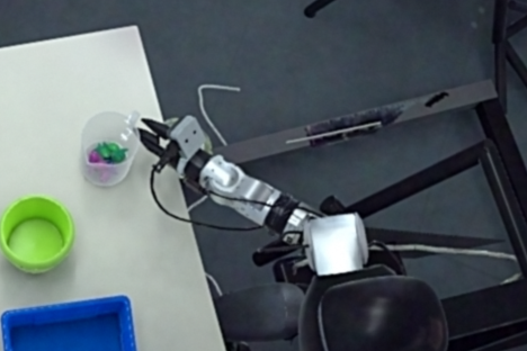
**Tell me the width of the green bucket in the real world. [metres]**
0.12m.

